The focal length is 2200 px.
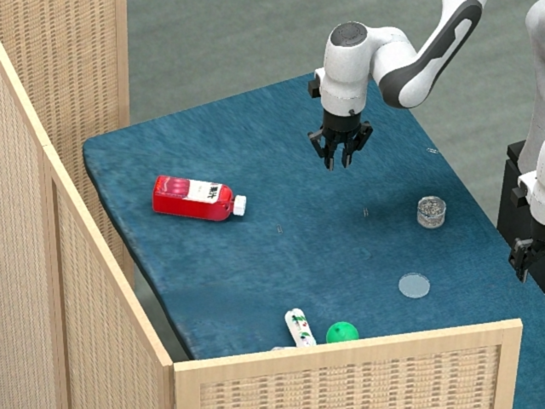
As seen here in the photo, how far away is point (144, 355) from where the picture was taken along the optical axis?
3132mm

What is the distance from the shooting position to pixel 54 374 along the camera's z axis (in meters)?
3.730

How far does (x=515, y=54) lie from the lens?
19.895 ft

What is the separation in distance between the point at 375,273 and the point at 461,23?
59.7 centimetres

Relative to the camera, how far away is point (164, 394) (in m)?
3.061

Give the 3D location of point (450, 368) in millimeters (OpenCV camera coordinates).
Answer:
(253, 234, 3131)

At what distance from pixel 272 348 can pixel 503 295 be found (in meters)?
0.513

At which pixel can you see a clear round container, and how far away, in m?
(433, 219), 4.534 m

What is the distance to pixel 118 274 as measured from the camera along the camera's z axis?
3.136 metres

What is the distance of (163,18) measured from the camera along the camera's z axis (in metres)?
6.137

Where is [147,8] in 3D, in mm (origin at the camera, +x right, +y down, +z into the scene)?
(-350, -551, 6166)

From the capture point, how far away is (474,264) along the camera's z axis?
448.6 cm

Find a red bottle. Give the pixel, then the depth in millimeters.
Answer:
(180, 191), 4527 millimeters

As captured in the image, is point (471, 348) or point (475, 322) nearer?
point (471, 348)

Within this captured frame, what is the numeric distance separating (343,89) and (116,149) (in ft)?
2.186

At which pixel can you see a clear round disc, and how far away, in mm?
(414, 280), 4448 mm

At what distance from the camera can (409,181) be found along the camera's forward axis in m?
4.650

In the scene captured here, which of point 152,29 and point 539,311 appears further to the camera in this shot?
point 152,29

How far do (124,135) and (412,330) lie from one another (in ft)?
2.652

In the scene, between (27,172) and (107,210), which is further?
(107,210)
